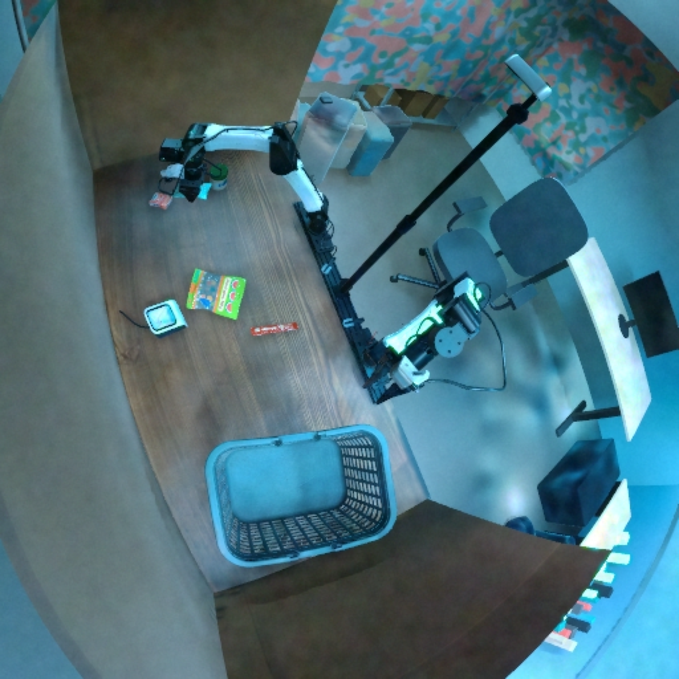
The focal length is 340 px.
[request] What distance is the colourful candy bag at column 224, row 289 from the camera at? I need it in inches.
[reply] 39.7
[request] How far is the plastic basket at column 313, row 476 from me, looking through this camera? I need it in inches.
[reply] 38.0
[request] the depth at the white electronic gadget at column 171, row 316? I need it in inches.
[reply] 35.9
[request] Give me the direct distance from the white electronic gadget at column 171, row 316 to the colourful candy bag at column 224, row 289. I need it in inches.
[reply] 7.4
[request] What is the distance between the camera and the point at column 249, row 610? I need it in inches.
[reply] 26.4
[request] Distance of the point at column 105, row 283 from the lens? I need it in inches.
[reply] 35.8
